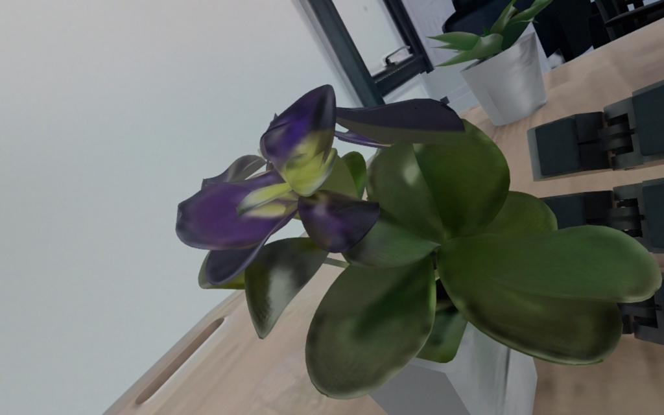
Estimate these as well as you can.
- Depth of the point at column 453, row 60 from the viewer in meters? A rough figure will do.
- 0.49 m
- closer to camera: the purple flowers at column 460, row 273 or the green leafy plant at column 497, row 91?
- the purple flowers
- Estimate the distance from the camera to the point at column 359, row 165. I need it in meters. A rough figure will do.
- 0.15 m
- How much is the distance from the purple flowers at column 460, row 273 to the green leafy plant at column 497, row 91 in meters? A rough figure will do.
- 0.49 m
